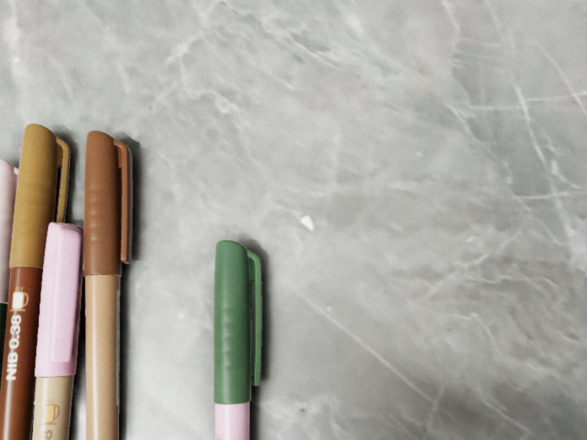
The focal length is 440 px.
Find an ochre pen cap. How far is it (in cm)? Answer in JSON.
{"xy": [47, 156], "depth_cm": 17.3}
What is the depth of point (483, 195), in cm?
17.3
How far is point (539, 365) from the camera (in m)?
0.16
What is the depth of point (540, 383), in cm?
15.8
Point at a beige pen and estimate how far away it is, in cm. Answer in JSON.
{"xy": [46, 431], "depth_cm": 15.2}
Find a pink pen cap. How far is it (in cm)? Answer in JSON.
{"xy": [59, 249], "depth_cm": 15.9}
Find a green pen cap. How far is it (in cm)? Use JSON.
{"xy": [246, 335], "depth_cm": 15.6}
